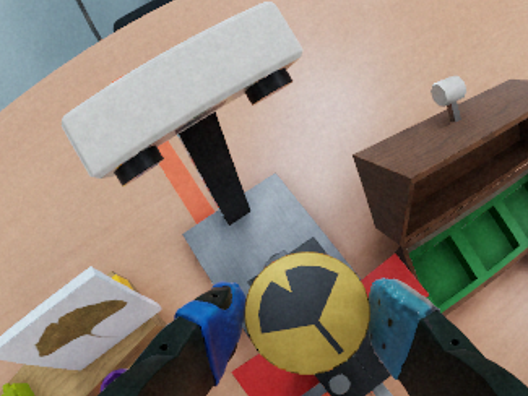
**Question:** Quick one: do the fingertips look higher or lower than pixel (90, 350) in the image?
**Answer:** higher

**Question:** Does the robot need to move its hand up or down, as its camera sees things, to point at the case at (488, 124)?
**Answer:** up

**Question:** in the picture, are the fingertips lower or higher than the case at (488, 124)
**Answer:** lower

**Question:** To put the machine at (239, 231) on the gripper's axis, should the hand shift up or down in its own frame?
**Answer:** down

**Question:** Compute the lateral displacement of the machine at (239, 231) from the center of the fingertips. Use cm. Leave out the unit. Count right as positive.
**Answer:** -4.5

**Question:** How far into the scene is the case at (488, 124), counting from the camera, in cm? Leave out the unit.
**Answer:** 21.0

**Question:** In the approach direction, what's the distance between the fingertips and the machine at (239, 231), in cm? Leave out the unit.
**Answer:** 15.6

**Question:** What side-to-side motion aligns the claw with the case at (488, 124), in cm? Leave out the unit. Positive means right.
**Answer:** 12.3

